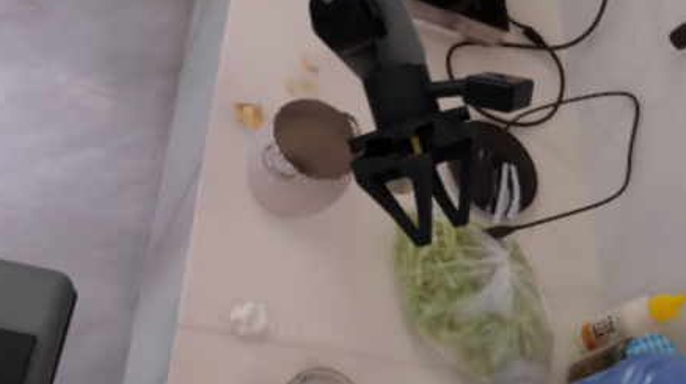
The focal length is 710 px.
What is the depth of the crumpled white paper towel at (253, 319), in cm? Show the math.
Actual size: about 4.1 cm
Opposite edges: (229, 317), (268, 321)
Size in pixels = sqrt((268 - 229)^2 + (321 - 317)^2) = 39 px
Distance = focal length * actual size / size in pixels = 710 * 4.1 / 39 = 74.6 cm
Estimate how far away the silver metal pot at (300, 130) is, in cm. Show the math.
Actual size: about 14.4 cm
Opposite edges: (274, 216), (329, 105)
Size in pixels = sqrt((329 - 274)^2 + (216 - 105)^2) = 124 px
Distance = focal length * actual size / size in pixels = 710 * 14.4 / 124 = 82.5 cm
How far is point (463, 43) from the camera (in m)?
1.16
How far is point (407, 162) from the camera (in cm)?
55.1
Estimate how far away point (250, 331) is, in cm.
75.8
